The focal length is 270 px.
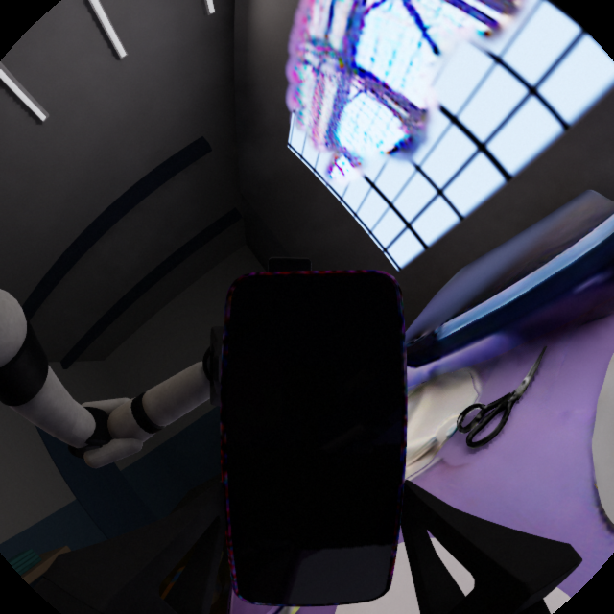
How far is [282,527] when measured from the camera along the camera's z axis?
0.082 meters

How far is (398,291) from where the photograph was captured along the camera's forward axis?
0.349 ft

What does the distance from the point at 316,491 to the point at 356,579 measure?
0.054 metres

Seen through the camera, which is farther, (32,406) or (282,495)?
(32,406)

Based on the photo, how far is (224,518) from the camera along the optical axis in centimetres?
8.2

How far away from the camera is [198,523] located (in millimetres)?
60

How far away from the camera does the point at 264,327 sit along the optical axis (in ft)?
0.338

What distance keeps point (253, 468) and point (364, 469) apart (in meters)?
0.042

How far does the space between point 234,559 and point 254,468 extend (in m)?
0.049

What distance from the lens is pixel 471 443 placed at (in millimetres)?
285

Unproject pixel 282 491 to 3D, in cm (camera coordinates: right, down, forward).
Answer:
(-0.9, 7.1, 8.7)

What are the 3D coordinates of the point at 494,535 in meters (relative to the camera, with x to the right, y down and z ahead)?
(0.048, 0.058, 0.039)

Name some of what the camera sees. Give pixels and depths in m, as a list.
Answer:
- black phone (281, 510): 0.084 m

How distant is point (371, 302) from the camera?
4.15 inches

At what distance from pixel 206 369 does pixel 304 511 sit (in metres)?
0.289

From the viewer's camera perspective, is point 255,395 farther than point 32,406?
No

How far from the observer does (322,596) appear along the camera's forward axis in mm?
71
